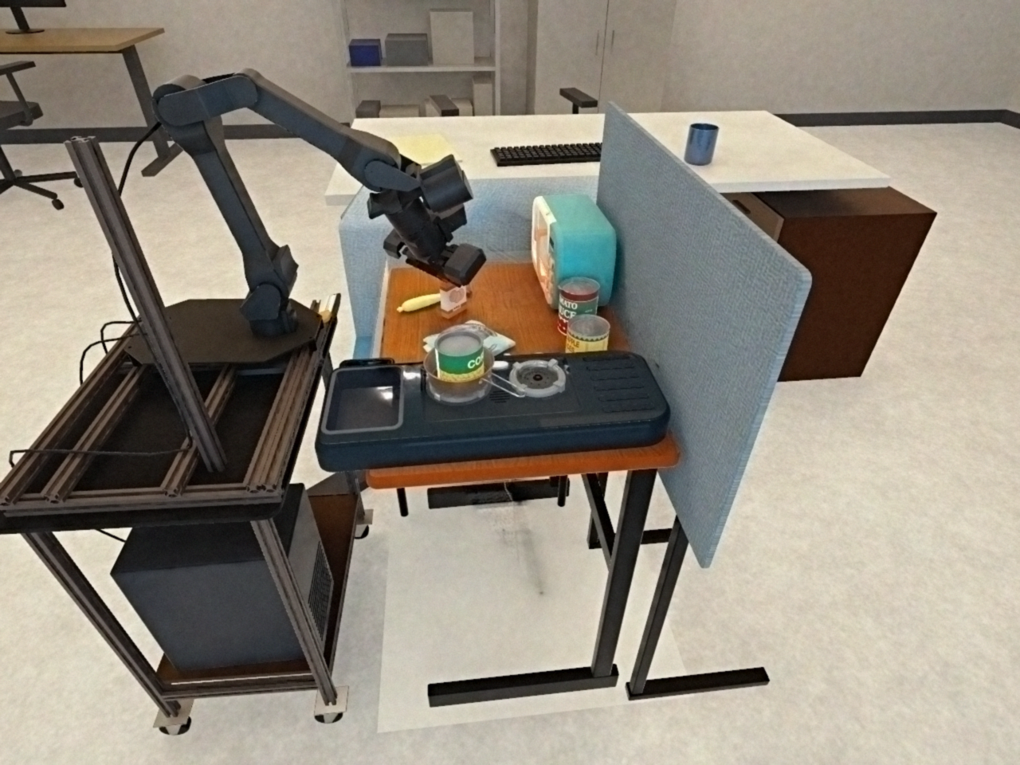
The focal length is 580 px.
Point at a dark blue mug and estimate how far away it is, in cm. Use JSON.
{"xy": [704, 151], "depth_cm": 161.4}
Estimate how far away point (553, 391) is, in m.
0.802
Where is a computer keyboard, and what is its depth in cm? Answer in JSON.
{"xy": [503, 155], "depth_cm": 163.7}
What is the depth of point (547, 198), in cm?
109.4
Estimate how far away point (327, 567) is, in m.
1.148
